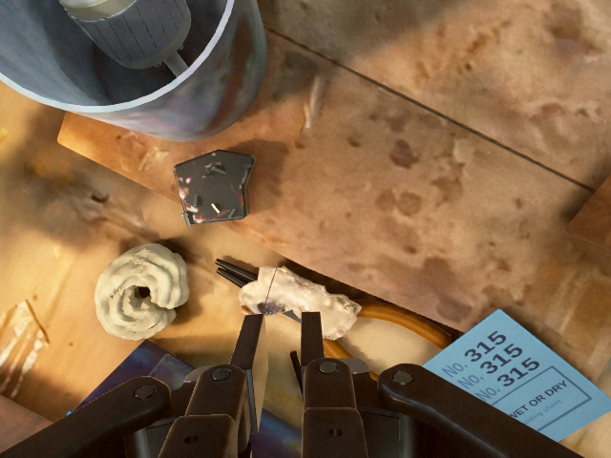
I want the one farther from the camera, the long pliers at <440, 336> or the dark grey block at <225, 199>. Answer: the long pliers
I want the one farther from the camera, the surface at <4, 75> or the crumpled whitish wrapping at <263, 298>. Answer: the crumpled whitish wrapping at <263, 298>
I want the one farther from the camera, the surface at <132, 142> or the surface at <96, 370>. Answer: the surface at <96, 370>
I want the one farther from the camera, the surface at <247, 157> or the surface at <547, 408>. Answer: the surface at <547, 408>
